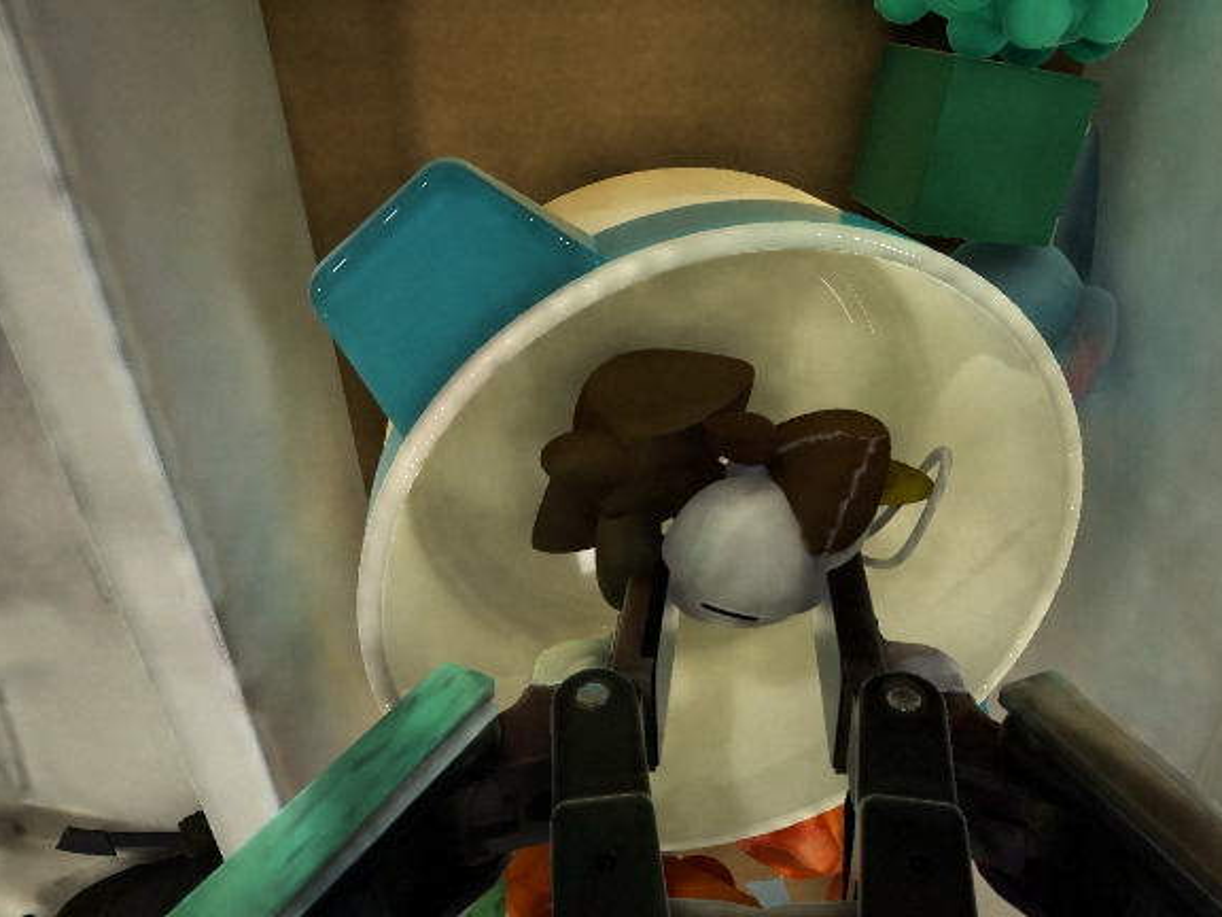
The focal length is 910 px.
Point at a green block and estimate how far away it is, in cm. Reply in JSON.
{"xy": [996, 122], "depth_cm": 15.6}
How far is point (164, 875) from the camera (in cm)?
92.1
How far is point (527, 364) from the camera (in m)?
0.180
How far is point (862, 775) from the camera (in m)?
0.113
